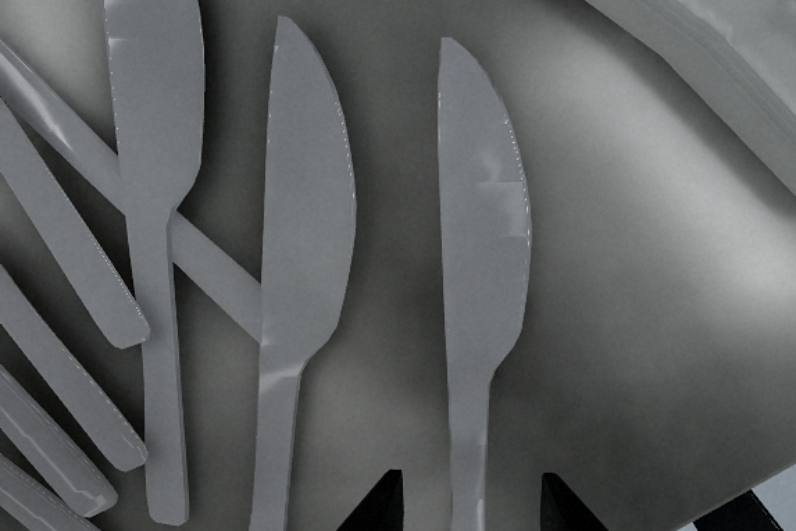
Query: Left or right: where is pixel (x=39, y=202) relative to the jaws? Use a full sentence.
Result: The lateral correction needed for pixel (x=39, y=202) is to the left.
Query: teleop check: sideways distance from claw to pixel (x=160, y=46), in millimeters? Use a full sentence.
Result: The horizontal offset in the image from the tool tip to pixel (x=160, y=46) is 61 mm left.
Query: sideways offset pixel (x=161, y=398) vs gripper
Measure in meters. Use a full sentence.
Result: Laterally, pixel (x=161, y=398) lies away from the gripper tips by 0.076 m left.
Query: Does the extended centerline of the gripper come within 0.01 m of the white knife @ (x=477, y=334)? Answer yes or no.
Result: No
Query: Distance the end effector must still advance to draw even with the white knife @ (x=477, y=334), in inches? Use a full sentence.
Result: For the fingertips to be even with the white knife @ (x=477, y=334), the arm must advance 0.5 in.
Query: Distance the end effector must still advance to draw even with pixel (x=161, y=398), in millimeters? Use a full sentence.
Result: Along where the gripper points, the separation between its tips and pixel (x=161, y=398) is 13 mm.
